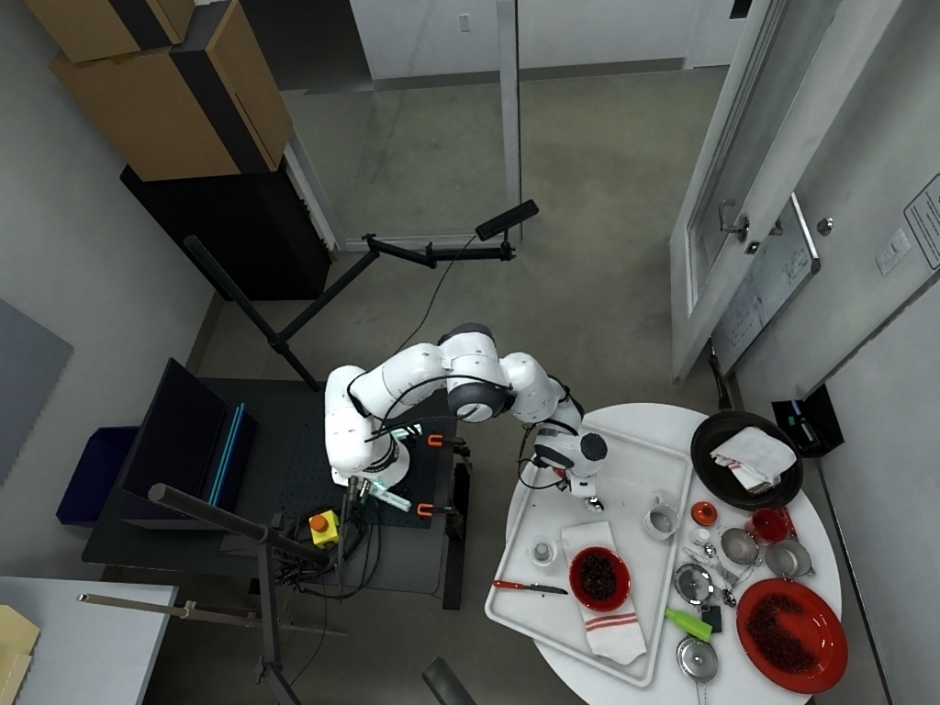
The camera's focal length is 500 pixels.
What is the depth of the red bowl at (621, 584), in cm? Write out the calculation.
Physical size: about 16.4 cm
Edges: (569, 579), (630, 579)
Size in the image = 630 - 569 = 61 px
Depth = focal length * physical size / size in the image = 500 * 16.4 / 61 = 134.4 cm
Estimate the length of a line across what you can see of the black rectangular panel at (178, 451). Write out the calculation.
Physical size: about 45.2 cm
Edges: (169, 529), (189, 371)
Size in the image = sqrt((189 - 169)^2 + (529 - 371)^2) = 159 px
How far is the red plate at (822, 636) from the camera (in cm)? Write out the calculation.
Physical size: about 25.9 cm
Edges: (758, 669), (826, 602)
Size in the image = sqrt((826 - 758)^2 + (669 - 602)^2) = 95 px
Depth = focal length * physical size / size in the image = 500 * 25.9 / 95 = 136.3 cm
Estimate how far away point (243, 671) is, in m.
2.02
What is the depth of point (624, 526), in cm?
147.0
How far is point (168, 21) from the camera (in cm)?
165.7
